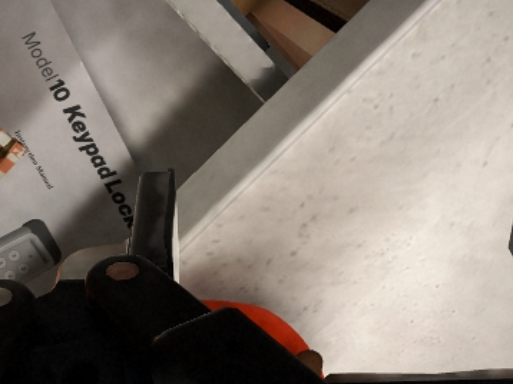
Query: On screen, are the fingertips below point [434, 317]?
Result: No.
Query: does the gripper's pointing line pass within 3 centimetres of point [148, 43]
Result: No.
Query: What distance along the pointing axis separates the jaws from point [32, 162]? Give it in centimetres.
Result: 21.7 centimetres.
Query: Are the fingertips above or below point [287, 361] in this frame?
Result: Above.
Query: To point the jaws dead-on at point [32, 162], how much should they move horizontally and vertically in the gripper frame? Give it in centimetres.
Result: Left 11.3 centimetres, then down 8.6 centimetres.
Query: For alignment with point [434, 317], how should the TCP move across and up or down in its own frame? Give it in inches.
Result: Right 2.5 inches, then down 4.2 inches.
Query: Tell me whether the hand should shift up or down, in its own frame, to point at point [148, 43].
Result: Down.
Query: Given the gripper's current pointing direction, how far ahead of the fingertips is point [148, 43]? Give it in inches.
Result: 9.4 inches.
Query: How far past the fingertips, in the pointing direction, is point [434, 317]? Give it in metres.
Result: 0.105 metres.
